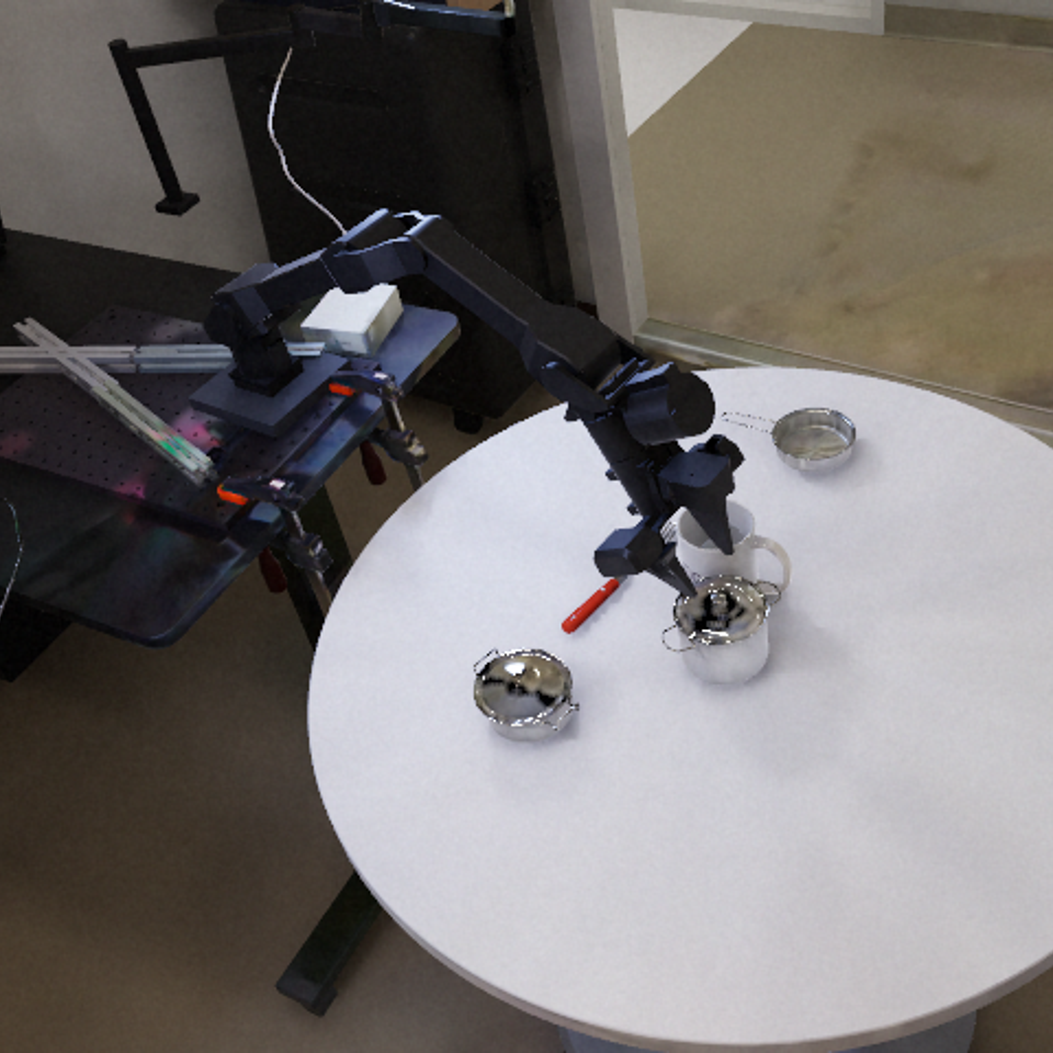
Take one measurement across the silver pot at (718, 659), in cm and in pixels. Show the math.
Actual span ~ 8.6 cm
Edge pixels: (682, 660), (767, 648)
Span in the image = sqrt((767 - 682)**2 + (660 - 648)**2) = 86 px
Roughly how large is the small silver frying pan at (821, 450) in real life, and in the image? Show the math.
Actual span ~ 9.9 cm
Edge pixels: (772, 439), (855, 439)
Span in the image = 855 - 772 = 83 px
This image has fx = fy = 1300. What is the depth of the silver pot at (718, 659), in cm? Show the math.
Distance = focal length * actual span / span in the image = 1300 * 8.6 / 86 = 130.0 cm
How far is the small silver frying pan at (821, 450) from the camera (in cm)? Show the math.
Distance = focal length * actual span / span in the image = 1300 * 9.9 / 83 = 155.1 cm
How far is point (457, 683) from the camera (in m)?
1.364
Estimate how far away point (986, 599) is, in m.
1.354
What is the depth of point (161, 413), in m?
1.578
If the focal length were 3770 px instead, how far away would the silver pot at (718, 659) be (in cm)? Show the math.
Distance = focal length * actual span / span in the image = 3770 * 8.6 / 86 = 377.0 cm
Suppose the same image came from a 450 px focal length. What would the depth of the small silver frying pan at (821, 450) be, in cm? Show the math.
Distance = focal length * actual span / span in the image = 450 * 9.9 / 83 = 53.7 cm
